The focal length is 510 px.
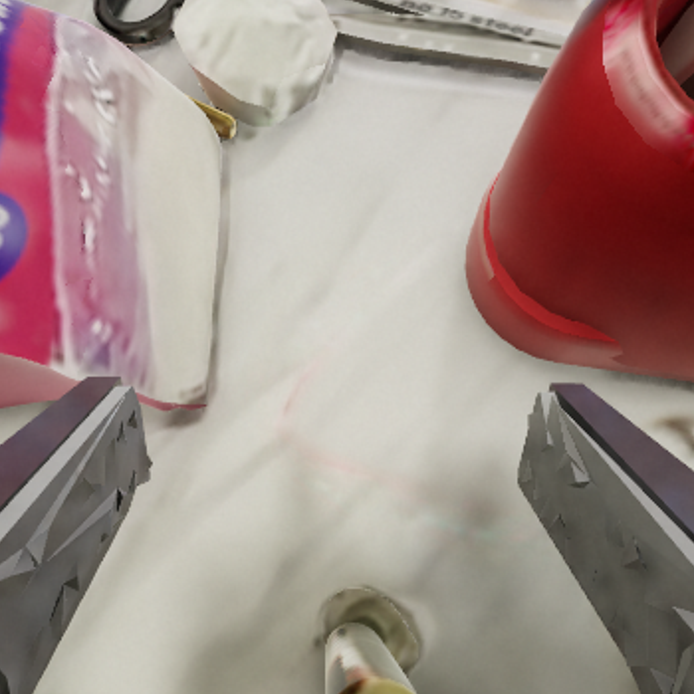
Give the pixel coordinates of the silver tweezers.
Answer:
(375,30)

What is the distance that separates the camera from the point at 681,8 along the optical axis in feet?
0.378

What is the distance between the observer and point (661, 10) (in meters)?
0.110

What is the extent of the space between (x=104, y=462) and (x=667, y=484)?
57mm

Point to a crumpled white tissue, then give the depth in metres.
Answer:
[262, 56], 0.187 metres

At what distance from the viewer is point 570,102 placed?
0.107 m

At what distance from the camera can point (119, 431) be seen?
0.060m

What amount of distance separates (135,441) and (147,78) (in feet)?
0.406

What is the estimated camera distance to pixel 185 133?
163 millimetres

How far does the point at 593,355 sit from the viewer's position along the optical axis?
0.155 meters

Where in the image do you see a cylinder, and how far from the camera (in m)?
(359, 623), 0.145 m

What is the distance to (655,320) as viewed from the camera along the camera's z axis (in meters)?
0.127

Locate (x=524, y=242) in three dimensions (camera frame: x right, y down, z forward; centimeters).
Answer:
(4.3, -2.0, 13.4)

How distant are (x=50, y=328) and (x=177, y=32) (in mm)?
118

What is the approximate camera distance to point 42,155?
115 millimetres

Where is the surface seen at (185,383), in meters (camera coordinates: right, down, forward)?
(-0.051, 0.017, 0.160)
